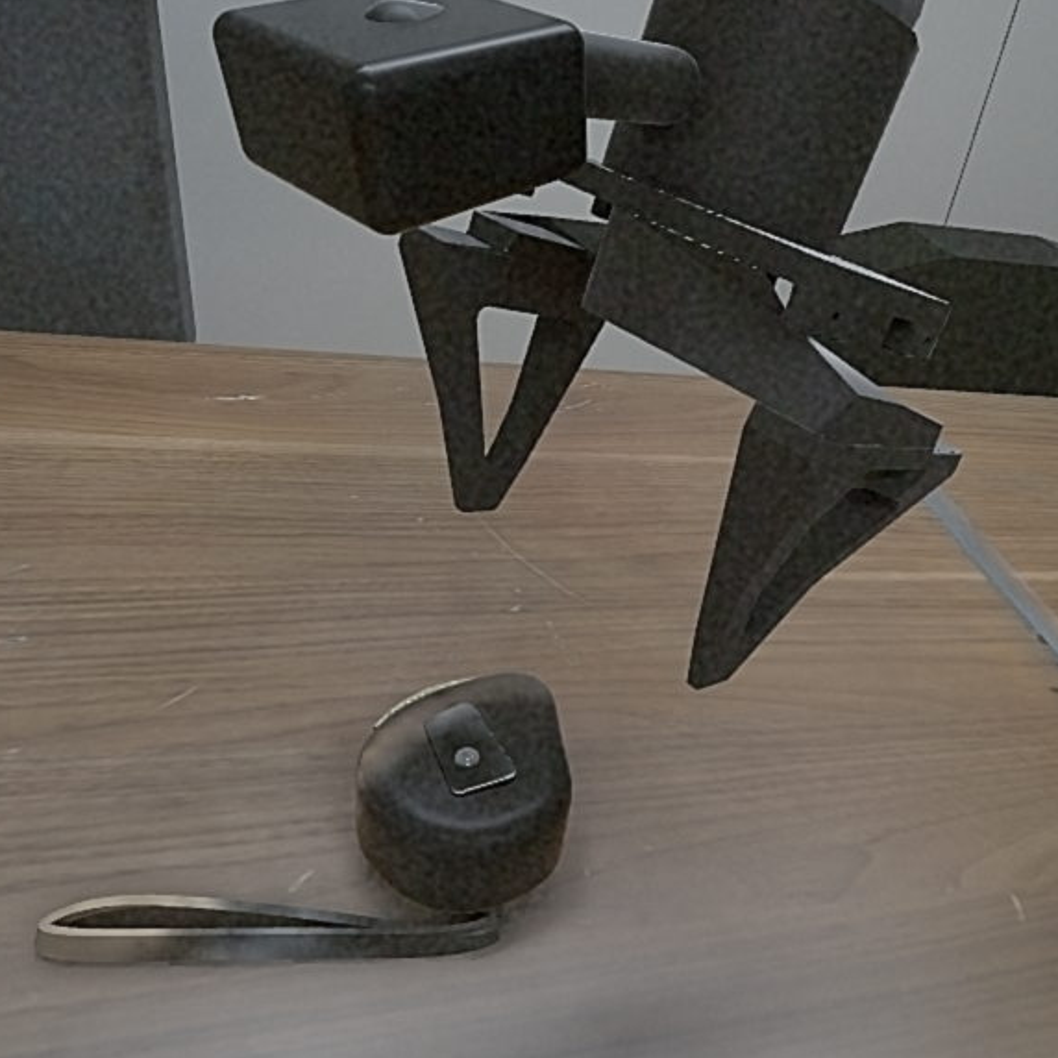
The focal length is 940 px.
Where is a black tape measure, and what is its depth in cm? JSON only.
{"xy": [472, 768], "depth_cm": 26.7}
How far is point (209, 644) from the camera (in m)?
0.34
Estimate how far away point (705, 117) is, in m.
0.18
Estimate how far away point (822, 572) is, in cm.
22.5
